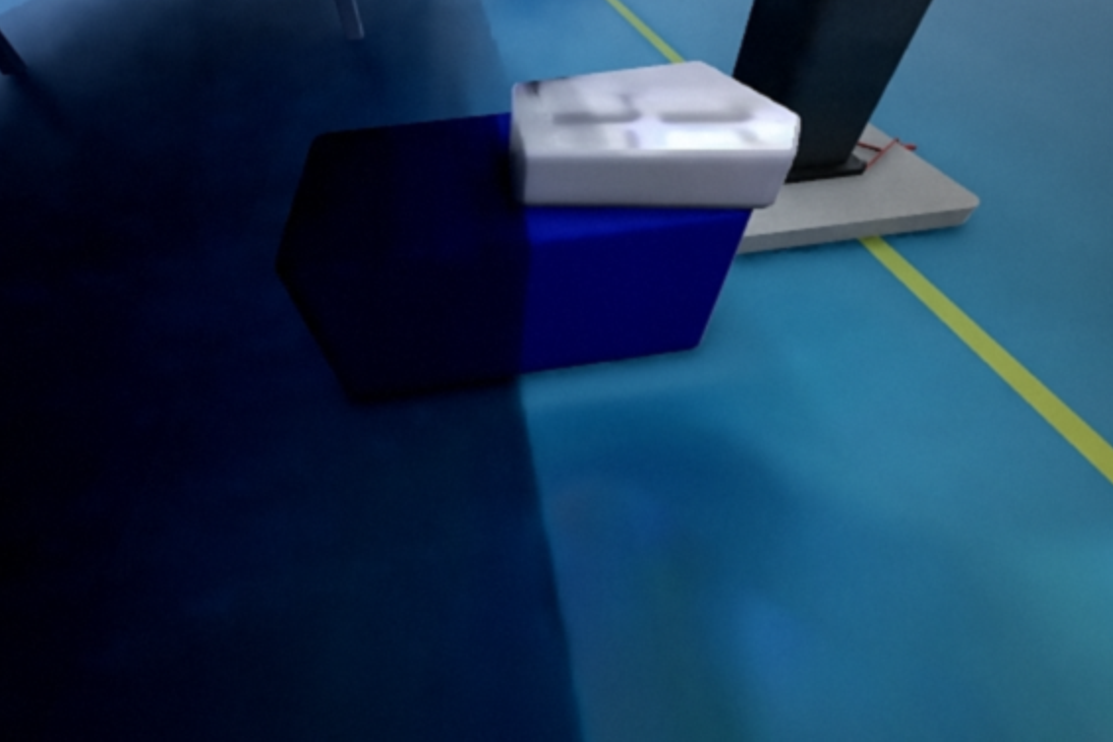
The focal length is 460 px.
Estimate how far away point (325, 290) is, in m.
0.41
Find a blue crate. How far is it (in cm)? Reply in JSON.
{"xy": [380, 296], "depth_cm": 42.9}
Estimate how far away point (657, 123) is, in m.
0.42
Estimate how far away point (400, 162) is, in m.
0.51
